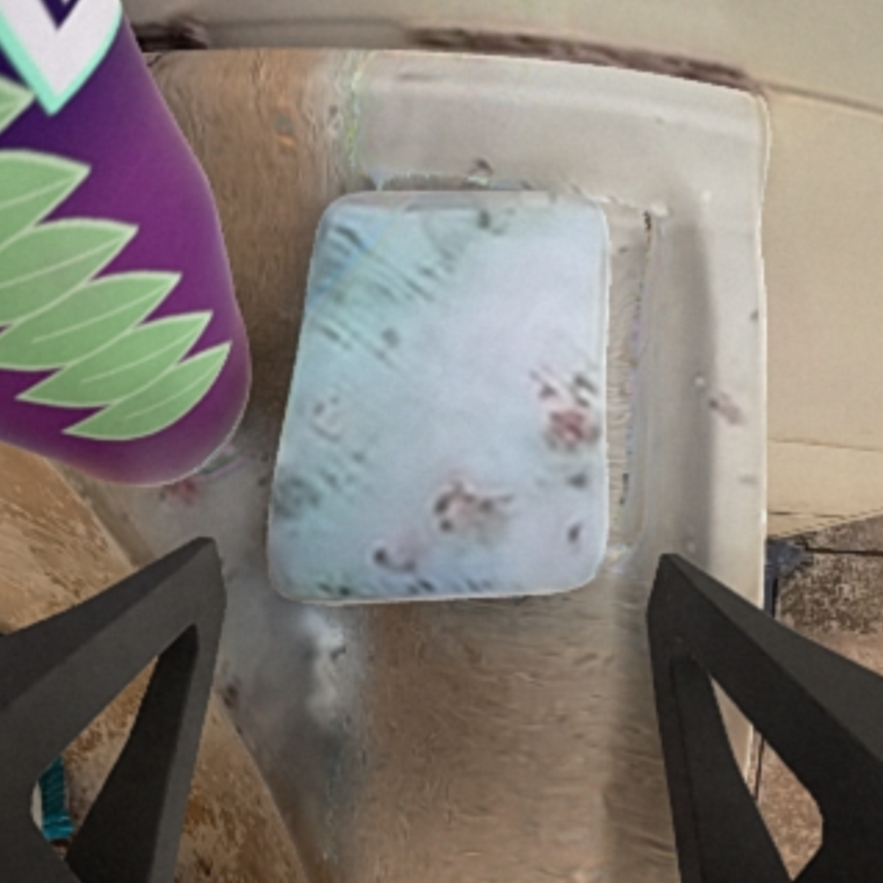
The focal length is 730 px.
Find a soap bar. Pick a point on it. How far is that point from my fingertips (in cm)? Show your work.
Where the fingertips would meet: at (436, 578), depth ≈ 11.7 cm
Soap bar: at (444, 377), depth ≈ 12.3 cm
Forward = object depth − fingertip depth = 12.3 − 11.7 = 0.6 cm
Right of the fingertips ≈ 0.1 cm
Down from the fingertips ≈ -3.3 cm
Distance = √(forward² + right² + down²) = √(0.6² + 0.1² + (-3.3)²) = 3.4 cm
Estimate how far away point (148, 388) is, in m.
0.098
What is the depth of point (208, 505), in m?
0.142
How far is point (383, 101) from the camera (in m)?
0.129
